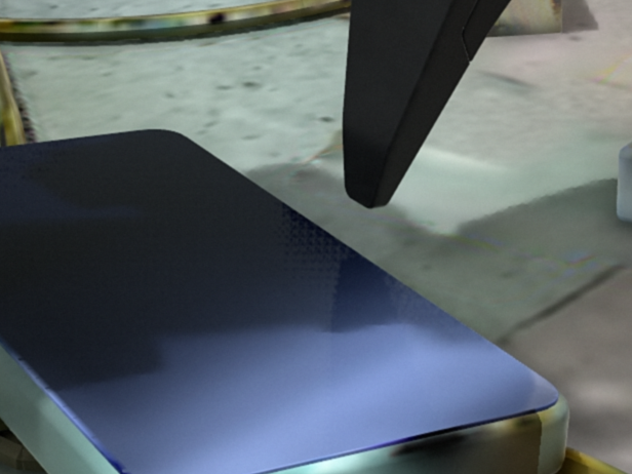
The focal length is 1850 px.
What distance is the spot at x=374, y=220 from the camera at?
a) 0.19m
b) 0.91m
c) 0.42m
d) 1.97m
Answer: c
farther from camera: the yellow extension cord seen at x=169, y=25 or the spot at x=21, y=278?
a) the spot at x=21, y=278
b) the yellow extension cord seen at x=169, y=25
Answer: b
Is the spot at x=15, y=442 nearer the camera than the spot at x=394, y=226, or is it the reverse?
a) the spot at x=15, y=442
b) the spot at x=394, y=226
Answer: a
